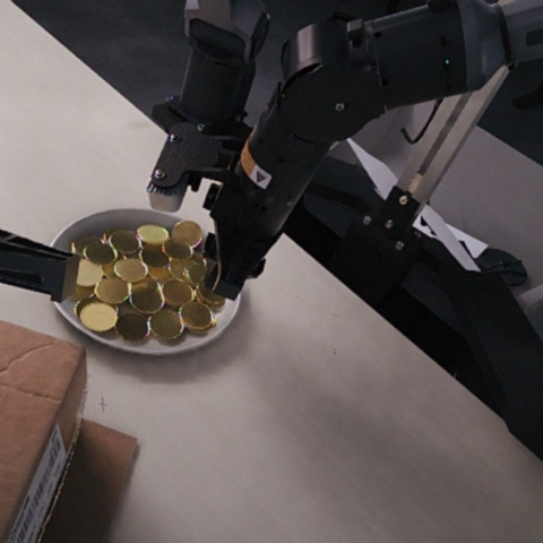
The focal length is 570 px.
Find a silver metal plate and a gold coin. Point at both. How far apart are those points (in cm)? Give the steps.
Silver metal plate: pixel (200, 338), depth ~ 54.7 cm
Gold coin: pixel (110, 286), depth ~ 56.1 cm
Difference in the image plane ~ 10.2 cm
Depth difference = 56.1 - 54.7 = 1.4 cm
Distance = sqrt(difference in the image plane**2 + depth difference**2) = sqrt(10.2**2 + 1.4**2) = 10.3 cm
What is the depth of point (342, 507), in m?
0.47
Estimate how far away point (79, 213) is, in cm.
64.0
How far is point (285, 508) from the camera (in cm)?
45.4
